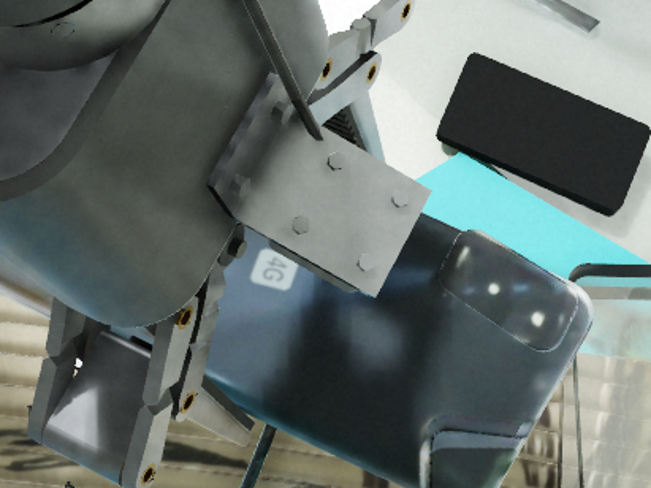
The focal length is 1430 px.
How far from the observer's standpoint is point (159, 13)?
244mm

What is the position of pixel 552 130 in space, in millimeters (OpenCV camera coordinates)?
(82, -41, 513)

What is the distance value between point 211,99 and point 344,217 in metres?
0.046

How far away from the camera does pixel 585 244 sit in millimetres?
511

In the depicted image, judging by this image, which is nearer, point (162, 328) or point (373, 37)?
point (162, 328)

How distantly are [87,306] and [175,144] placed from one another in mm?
47

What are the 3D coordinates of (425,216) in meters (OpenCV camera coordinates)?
(0.030, -0.008, 0.429)

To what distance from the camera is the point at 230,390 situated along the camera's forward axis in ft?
1.331

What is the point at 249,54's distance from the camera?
283 millimetres

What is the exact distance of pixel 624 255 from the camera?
510 mm

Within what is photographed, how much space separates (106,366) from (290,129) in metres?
0.080

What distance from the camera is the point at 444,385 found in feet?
1.349

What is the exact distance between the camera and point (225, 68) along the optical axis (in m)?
0.275

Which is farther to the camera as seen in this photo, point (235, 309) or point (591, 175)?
point (591, 175)

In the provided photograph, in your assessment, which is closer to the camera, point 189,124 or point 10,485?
point 189,124

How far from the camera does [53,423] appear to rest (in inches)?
13.53

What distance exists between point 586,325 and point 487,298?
0.031 m

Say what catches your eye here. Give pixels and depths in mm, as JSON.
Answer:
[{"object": "black rectangular block", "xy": [536, 143], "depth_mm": 513}]
